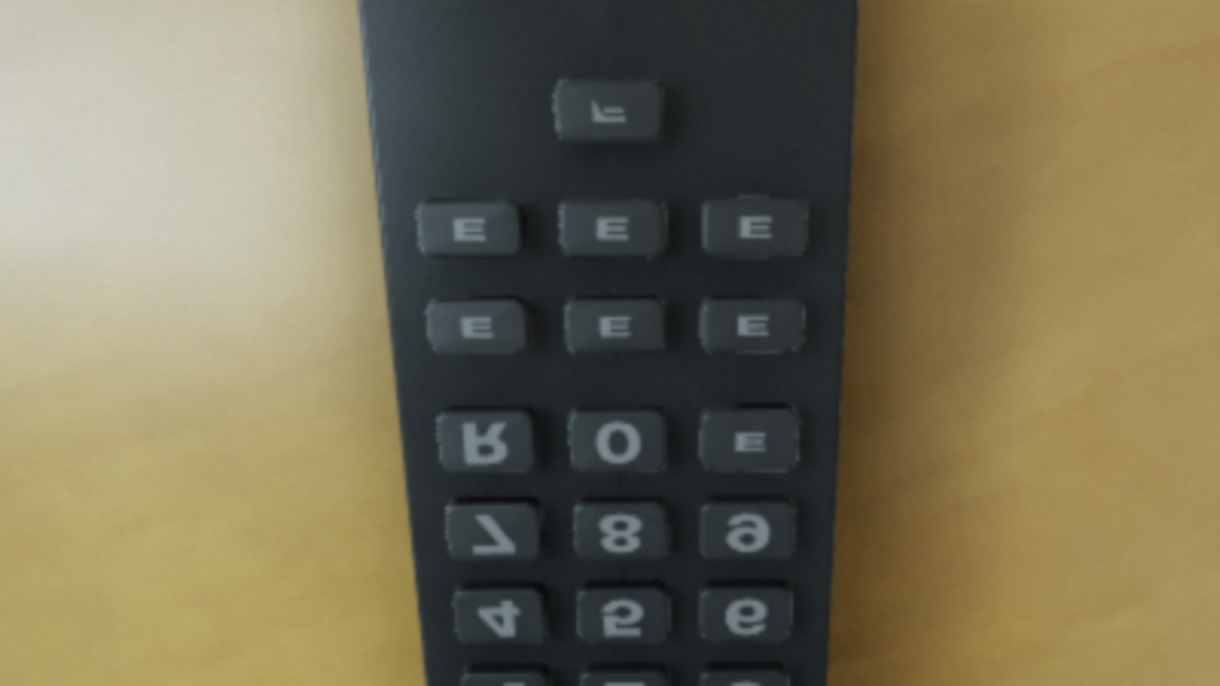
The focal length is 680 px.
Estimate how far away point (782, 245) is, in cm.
6.7
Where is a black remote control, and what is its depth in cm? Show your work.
Location: (660, 318)
Edges: (402, 463), (837, 463)
Size in the image = 837 - 402 = 435 px
Actual size ≈ 4.8 cm
Distance from the camera = focal length * actual size / size in the image = 680 * 4.8 / 435 = 7.5 cm
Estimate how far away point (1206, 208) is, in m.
0.093
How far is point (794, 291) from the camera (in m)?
0.070
